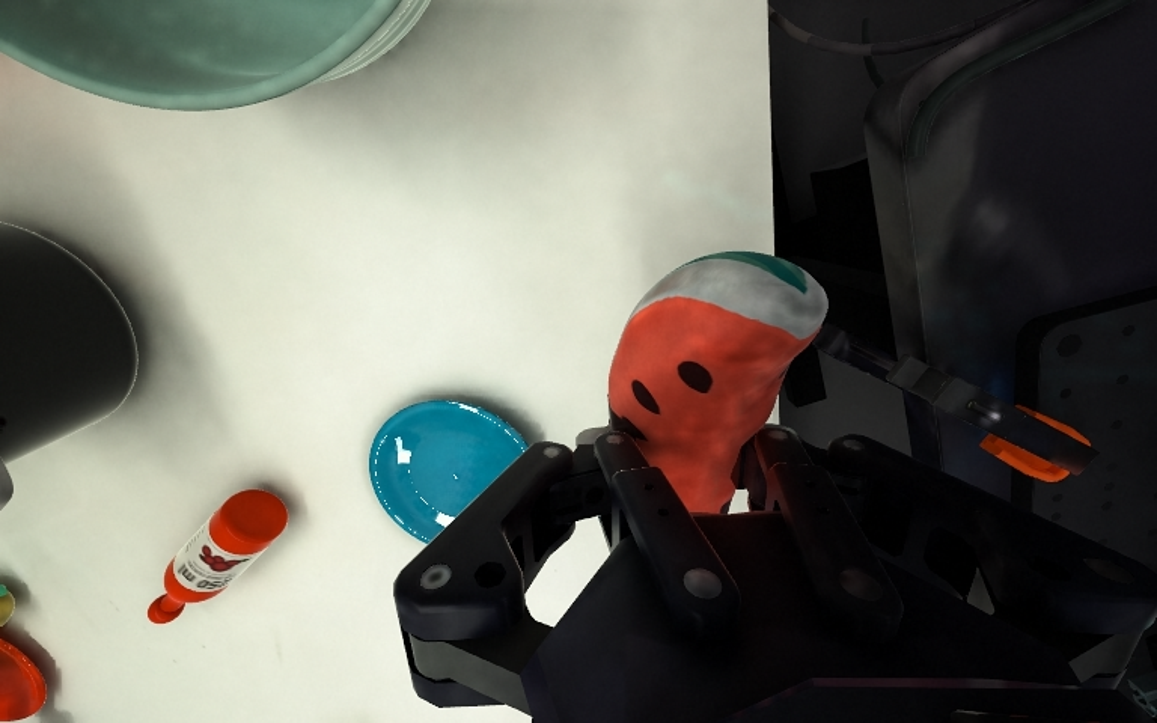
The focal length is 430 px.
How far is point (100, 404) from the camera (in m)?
0.212
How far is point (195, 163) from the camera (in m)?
0.197
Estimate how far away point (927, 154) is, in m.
0.187
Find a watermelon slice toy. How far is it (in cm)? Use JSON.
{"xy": [761, 311], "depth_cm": 8.5}
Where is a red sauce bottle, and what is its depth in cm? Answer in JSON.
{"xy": [208, 567], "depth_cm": 23.2}
